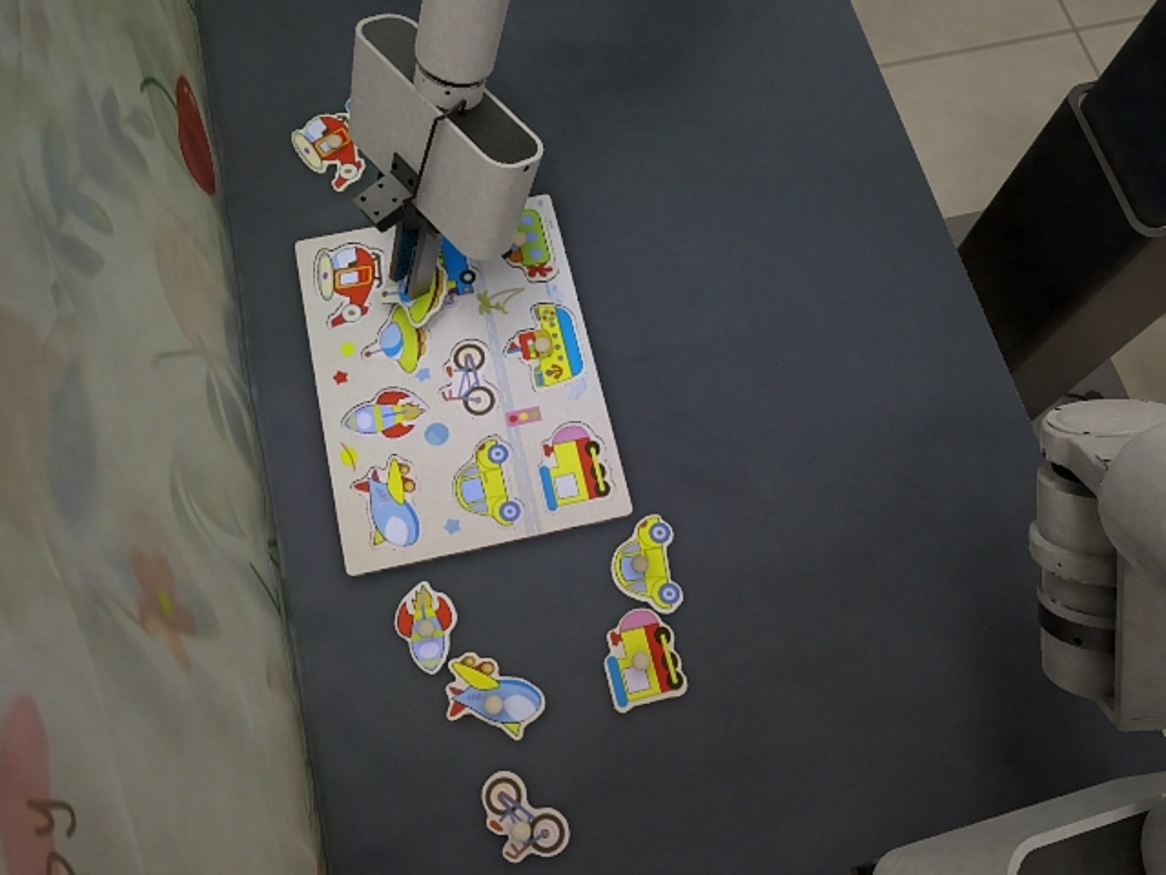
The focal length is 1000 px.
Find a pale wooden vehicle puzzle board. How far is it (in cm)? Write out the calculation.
Position in the image: (425, 487)
Endpoints: (320, 410), (591, 351)
Size in the image = √((591 - 320)² + (410 - 351)²) = 277 px
Real size ≈ 22.2 cm
Depth = focal length · real size / size in the image = 1000 · 22.2 / 277 = 80.1 cm
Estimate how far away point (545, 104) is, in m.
0.912
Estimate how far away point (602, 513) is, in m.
0.772
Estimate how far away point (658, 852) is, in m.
0.695
